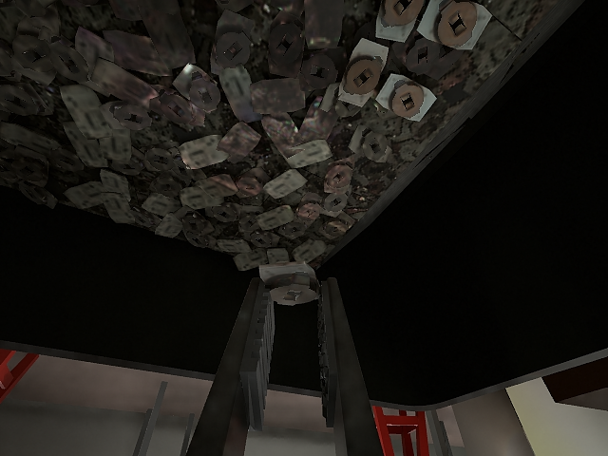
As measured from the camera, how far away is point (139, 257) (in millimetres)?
252

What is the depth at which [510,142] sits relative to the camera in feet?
0.962

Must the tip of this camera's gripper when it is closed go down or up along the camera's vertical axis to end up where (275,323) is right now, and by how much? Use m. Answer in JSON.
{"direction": "down", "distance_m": 0.062}

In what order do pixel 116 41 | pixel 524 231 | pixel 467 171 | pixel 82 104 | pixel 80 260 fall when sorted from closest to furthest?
pixel 116 41 < pixel 82 104 < pixel 80 260 < pixel 524 231 < pixel 467 171

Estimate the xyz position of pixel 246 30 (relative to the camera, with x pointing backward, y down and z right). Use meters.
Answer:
(-0.145, -0.098, -0.029)

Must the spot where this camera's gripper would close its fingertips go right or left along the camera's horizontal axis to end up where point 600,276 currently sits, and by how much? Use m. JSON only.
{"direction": "right", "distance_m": 0.214}

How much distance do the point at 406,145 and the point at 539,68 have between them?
0.216 m

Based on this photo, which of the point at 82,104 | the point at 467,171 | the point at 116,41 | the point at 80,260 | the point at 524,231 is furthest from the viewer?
the point at 467,171

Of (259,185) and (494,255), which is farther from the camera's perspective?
(494,255)

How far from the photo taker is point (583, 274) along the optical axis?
0.215 metres

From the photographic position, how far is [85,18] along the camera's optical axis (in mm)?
142

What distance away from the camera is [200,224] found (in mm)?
224

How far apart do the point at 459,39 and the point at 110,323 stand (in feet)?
0.919

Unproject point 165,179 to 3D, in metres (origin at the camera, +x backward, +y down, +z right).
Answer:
(-0.203, -0.034, -0.097)

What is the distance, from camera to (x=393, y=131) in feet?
0.604

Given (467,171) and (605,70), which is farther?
(467,171)

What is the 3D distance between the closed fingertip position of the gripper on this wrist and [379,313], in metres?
0.266

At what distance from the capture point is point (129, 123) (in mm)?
173

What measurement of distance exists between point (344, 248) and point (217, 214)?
20.2 cm

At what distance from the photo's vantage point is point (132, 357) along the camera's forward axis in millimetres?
210

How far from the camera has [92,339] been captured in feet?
0.672

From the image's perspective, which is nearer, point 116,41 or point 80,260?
point 116,41

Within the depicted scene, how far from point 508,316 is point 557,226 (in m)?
0.085

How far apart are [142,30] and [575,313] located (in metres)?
0.330

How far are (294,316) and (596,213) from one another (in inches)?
10.23

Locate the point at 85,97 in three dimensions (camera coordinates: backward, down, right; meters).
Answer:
(-0.166, -0.074, -0.124)

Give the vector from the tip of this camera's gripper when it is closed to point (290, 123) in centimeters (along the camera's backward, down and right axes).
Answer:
(-6.6, -9.1, -0.5)
